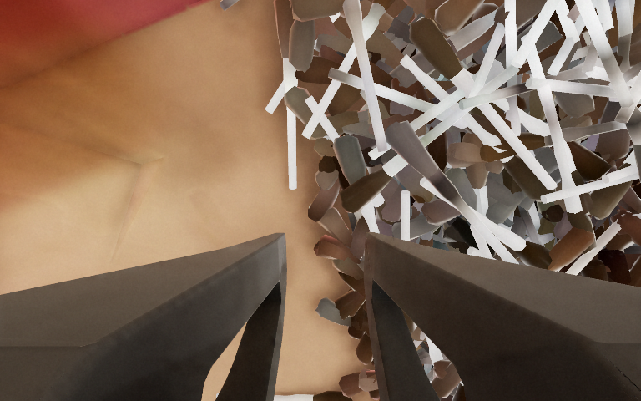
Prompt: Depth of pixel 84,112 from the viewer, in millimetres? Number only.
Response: 114

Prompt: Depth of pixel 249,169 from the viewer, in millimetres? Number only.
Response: 121

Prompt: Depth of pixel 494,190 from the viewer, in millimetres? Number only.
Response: 107

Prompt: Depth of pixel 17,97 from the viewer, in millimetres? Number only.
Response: 113

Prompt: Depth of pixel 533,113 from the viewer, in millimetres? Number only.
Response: 102

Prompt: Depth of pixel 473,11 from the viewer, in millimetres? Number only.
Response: 88

